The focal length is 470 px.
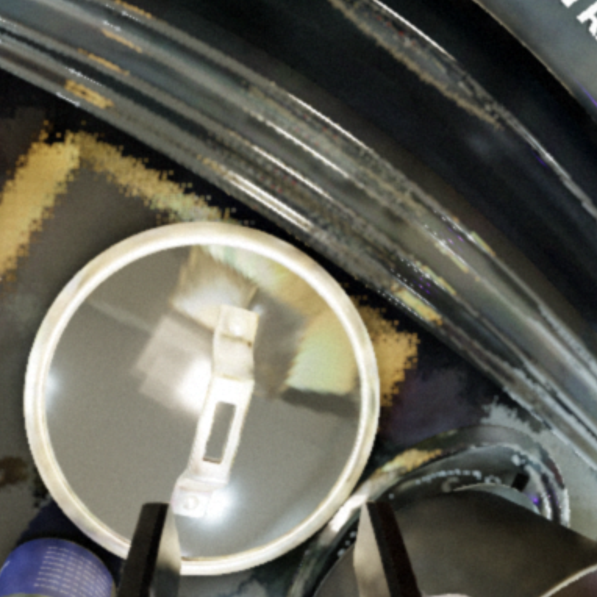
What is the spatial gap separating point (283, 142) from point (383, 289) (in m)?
0.093

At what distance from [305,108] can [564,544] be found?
228mm

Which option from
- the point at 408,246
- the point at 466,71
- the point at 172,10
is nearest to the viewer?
the point at 466,71

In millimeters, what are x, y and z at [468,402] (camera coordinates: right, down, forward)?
(104, 60, 265)

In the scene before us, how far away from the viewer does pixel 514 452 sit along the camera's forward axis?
0.899ft

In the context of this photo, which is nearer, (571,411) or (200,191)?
(200,191)

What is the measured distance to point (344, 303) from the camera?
0.231 metres

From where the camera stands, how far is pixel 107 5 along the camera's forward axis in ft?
0.614

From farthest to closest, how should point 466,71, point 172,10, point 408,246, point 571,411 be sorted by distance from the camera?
point 571,411
point 408,246
point 172,10
point 466,71

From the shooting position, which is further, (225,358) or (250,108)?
(250,108)

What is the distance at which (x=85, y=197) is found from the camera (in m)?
0.207

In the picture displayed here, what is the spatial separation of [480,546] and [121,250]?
8.16 inches

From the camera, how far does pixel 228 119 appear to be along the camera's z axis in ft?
0.703

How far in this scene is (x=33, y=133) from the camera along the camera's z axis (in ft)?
0.656

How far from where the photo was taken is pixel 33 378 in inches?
7.29

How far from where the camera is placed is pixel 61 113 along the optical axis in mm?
205

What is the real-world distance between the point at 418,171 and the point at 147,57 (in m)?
0.146

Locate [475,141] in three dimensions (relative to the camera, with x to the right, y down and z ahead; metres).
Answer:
(0.079, -0.072, 0.192)

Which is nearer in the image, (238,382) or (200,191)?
(238,382)

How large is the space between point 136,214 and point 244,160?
59 millimetres

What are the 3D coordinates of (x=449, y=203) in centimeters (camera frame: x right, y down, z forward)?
(7.8, -5.0, 23.1)

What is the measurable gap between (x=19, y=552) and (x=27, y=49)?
259 millimetres

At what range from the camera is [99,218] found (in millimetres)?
209
